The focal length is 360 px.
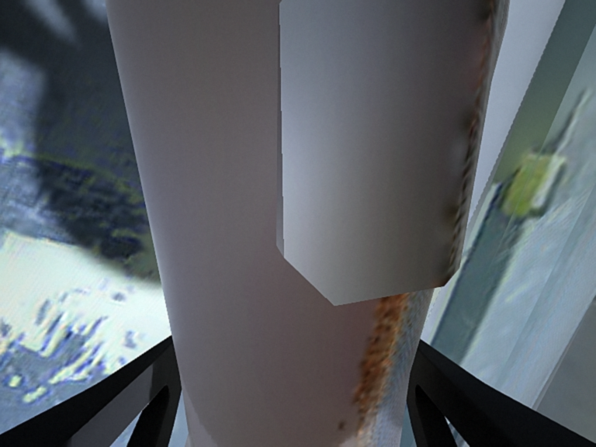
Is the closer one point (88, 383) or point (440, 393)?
point (440, 393)

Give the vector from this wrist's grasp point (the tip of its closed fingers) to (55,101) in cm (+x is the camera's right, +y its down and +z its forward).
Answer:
(-8.7, -8.5, 1.7)

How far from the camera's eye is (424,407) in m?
0.10

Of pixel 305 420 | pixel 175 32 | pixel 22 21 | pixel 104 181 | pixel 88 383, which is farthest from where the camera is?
pixel 88 383

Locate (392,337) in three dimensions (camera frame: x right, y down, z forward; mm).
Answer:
(17, 21, 65)

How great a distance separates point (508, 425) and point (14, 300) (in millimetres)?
181

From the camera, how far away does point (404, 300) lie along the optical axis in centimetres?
6.2

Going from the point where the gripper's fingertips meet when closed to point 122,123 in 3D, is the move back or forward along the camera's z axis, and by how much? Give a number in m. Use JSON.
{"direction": "forward", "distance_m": 0.026}

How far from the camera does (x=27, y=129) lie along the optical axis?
131 mm

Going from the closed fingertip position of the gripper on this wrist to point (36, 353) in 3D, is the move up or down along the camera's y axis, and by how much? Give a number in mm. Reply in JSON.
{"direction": "down", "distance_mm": 19}

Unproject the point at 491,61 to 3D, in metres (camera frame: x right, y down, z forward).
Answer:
(0.022, -0.018, 0.040)

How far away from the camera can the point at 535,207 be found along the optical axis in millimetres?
193

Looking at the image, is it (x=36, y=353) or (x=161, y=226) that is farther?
(x=36, y=353)

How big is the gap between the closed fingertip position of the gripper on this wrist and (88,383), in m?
0.13

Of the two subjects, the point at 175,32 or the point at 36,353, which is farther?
the point at 36,353

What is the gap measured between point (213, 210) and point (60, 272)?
0.460ft

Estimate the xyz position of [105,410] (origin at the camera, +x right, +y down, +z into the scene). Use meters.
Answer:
(-0.037, 0.036, 0.069)

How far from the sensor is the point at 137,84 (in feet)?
0.15

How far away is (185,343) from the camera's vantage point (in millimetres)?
67

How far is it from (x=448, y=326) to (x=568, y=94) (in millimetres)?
141

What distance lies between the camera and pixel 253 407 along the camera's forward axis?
0.217ft

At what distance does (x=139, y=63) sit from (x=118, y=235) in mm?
127

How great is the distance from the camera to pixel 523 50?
180 mm

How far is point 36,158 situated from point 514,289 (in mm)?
249

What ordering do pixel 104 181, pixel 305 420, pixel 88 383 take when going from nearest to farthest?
pixel 305 420, pixel 104 181, pixel 88 383

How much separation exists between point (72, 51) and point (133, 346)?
0.13m

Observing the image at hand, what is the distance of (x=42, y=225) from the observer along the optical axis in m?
0.14
